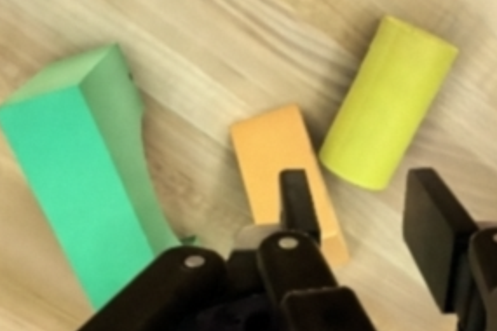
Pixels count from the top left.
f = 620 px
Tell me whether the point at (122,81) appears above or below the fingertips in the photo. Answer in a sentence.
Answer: In the photo, the point at (122,81) is above the fingertips.
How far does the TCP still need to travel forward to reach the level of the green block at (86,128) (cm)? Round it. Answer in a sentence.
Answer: The green block at (86,128) is 8 centimeters ahead.
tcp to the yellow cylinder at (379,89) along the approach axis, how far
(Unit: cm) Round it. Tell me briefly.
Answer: Still 12 centimeters.
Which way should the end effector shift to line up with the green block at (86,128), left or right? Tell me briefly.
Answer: Going by the photo, left.
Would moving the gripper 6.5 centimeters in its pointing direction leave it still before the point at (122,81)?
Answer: yes
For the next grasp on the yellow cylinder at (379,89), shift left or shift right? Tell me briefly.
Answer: The yellow cylinder at (379,89)? right.
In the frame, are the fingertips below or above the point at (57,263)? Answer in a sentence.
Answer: The fingertips appear above the point at (57,263) in the frame.
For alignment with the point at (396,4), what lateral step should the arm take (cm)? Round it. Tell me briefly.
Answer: About 5 centimeters right, I think.
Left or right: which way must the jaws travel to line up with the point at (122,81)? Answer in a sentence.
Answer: I'm going with left.
